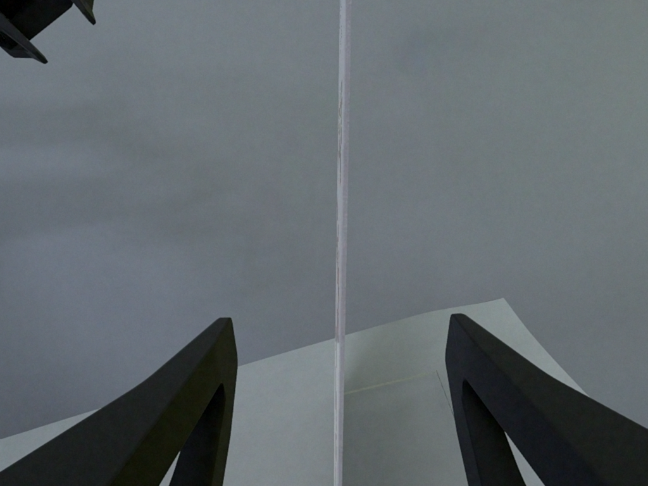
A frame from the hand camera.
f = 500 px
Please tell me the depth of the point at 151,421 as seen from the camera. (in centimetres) 6.8 centimetres
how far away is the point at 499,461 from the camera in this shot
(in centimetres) 9.6 centimetres
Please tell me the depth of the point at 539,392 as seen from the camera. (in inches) 2.9 inches
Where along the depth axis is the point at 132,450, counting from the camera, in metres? 0.062 metres
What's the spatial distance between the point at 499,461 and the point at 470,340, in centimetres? 2.4 centimetres
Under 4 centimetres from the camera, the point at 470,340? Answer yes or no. no
